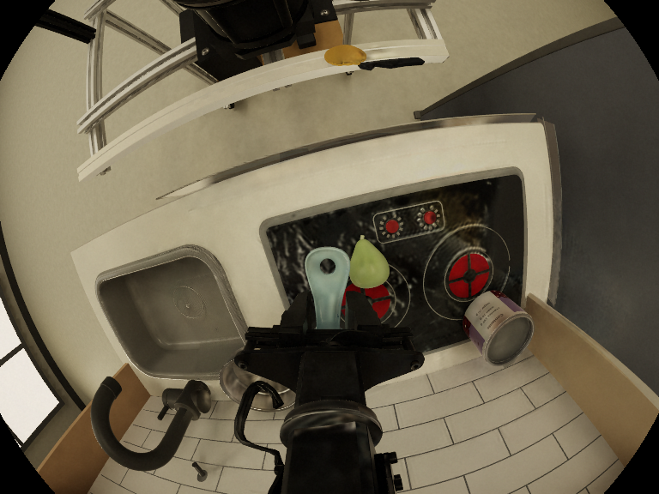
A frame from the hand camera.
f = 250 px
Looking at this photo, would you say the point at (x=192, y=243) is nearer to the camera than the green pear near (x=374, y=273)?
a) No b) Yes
a)
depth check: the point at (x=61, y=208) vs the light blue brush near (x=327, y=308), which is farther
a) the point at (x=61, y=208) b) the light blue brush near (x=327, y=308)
a)
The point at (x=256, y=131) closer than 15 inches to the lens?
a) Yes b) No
b)
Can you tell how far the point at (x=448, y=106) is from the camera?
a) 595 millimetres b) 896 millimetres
a)
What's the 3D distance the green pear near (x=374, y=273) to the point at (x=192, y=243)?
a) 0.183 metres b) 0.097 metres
a)
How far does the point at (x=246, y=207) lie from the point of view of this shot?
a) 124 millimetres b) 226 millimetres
b)
